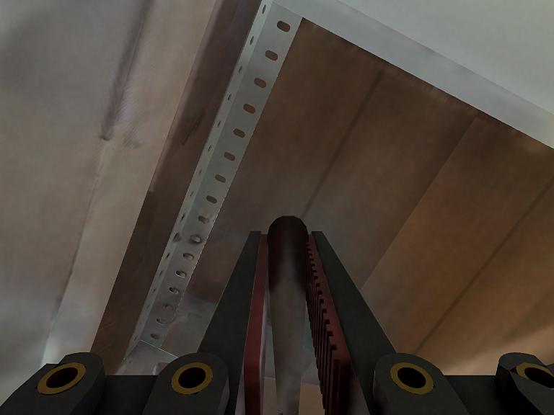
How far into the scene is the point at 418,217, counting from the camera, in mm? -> It's about 328 millimetres away.
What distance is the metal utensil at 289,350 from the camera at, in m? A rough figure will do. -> The depth is 0.12 metres.
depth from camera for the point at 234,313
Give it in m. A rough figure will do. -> Roughly 0.07 metres.
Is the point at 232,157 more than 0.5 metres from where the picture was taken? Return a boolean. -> false
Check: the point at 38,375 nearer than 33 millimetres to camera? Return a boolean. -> false
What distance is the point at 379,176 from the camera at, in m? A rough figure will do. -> The camera is 0.32 metres from the point at 379,176.
